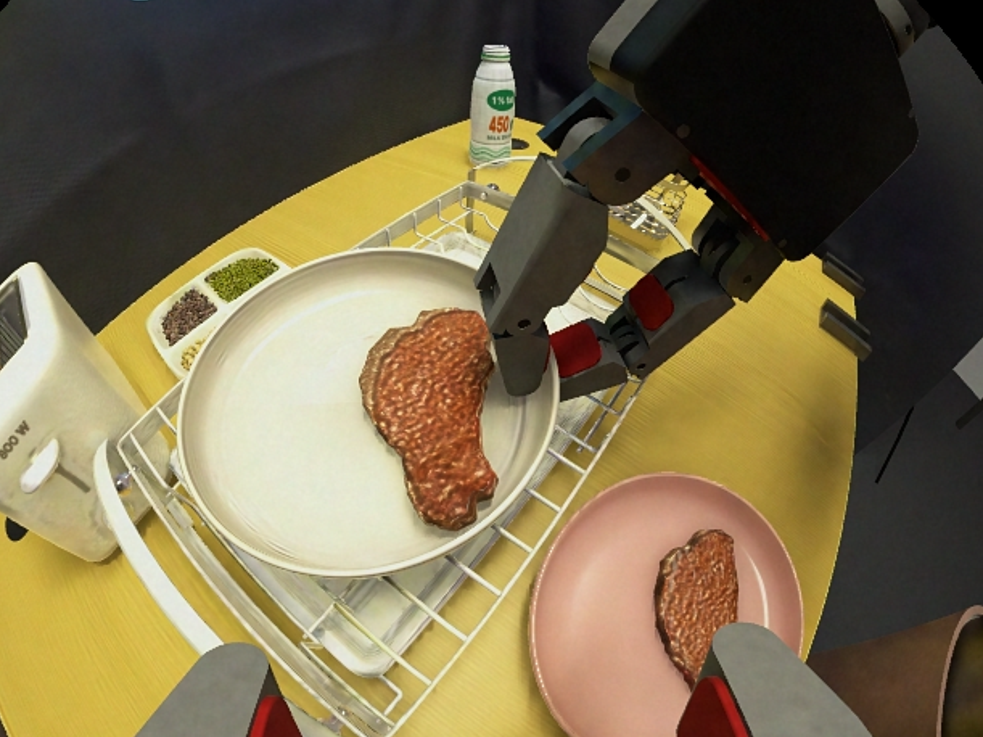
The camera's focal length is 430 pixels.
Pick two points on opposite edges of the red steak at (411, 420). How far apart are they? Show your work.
Real size ≈ 5.8 cm
Opposite edges: (371, 422), (480, 419)
Size in pixels = √((480 − 371)² + (422 − 419)²) = 109 px
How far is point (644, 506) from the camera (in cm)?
29.9
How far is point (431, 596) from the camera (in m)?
0.255
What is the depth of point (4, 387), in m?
0.152
